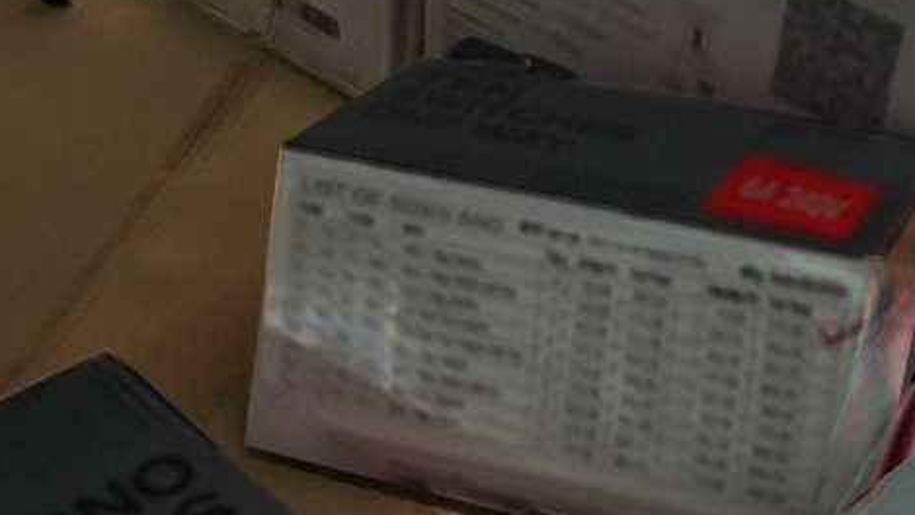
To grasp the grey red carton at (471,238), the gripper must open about 7.2 cm.
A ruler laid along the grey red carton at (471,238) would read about 10.5 cm.
